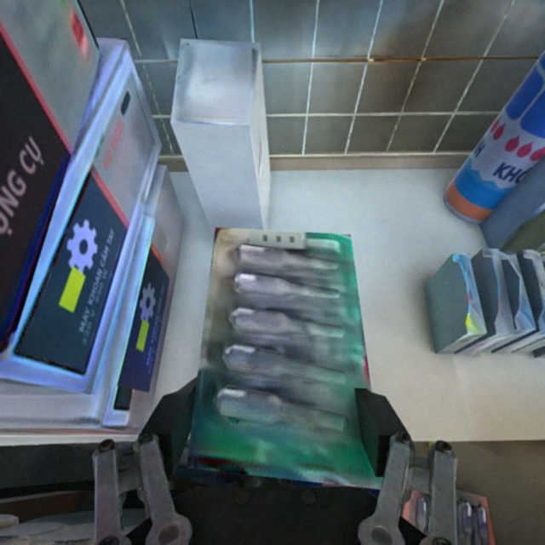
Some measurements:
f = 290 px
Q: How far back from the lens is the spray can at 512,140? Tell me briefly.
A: Somewhere near 9.8in.
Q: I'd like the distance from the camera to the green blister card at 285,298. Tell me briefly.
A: 7.0in.
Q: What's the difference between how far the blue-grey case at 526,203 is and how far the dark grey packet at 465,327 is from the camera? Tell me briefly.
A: Depth difference is 2.0in.
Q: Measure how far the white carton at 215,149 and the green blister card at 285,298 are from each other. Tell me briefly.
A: Close to 4.5in.
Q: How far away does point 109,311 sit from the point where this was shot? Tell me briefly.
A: Around 7.1in.
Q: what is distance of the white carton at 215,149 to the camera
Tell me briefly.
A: Roughly 7.8in from the viewpoint.
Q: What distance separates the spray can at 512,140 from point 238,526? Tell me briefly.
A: It's about 13.0in.
